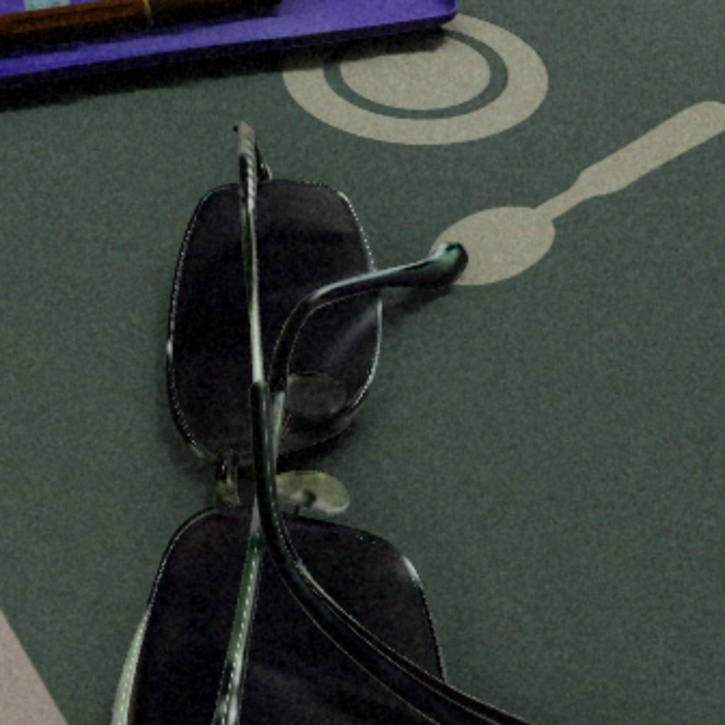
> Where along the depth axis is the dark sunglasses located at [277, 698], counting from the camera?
11.7 cm.
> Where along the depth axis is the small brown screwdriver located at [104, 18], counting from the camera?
23.1 cm.
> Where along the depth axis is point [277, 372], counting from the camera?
13.3 cm.
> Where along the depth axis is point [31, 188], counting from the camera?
19.7 cm.
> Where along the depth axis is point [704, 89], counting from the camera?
23.0 cm.
